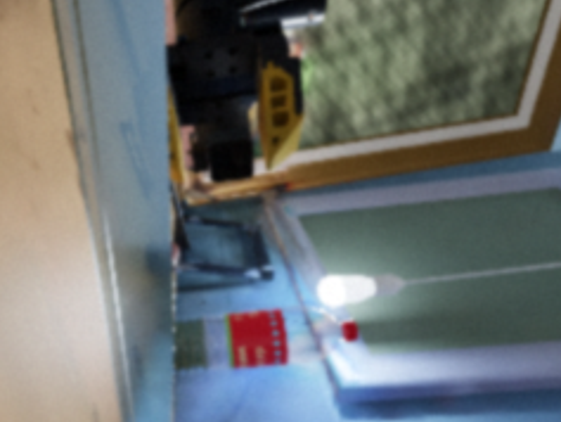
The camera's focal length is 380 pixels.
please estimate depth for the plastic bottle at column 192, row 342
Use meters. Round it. The camera is 0.5 m from the plastic bottle at column 192, row 342.
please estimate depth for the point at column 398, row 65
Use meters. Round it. The camera is 1.2 m from the point at column 398, row 65.
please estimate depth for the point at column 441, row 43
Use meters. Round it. The camera is 1.2 m from the point at column 441, row 43.
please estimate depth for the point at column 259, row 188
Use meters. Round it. The camera is 1.2 m from the point at column 259, row 188.
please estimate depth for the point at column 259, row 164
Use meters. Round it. The camera is 1.2 m from the point at column 259, row 164.
